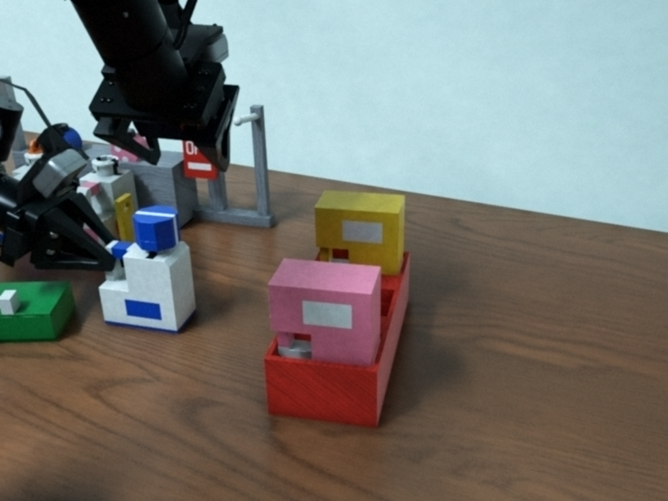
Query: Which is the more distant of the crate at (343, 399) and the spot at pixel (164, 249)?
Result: the spot at pixel (164, 249)
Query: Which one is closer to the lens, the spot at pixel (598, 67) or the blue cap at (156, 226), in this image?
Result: the blue cap at (156, 226)
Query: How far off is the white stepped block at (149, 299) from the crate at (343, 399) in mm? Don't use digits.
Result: two hundred forty-seven millimetres
